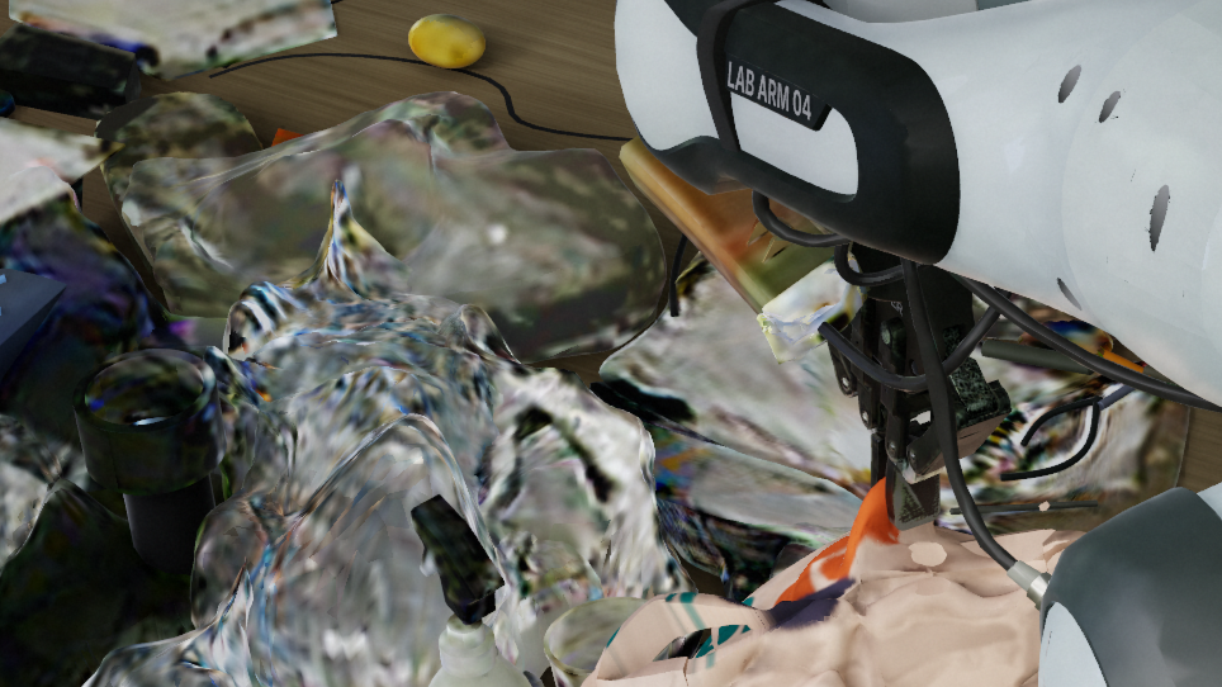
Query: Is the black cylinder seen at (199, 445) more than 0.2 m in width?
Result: no
